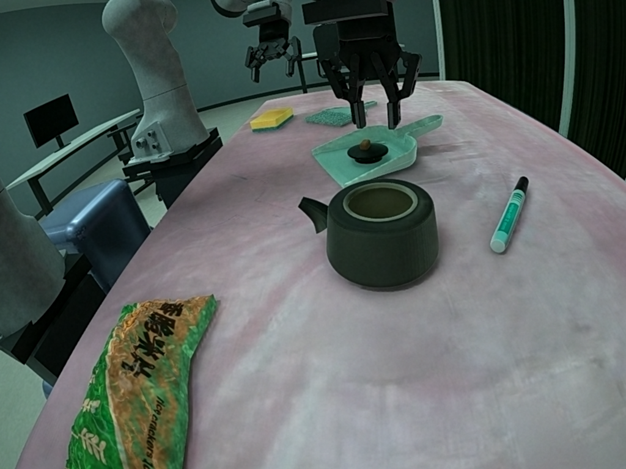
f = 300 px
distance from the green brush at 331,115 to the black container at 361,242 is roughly 51.1 cm
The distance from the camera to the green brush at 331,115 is 64.4 cm.
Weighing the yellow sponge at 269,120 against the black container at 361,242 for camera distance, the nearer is the black container.
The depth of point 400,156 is 36.9 cm.
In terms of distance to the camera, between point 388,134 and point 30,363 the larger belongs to point 388,134.
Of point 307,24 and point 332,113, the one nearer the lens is point 307,24.
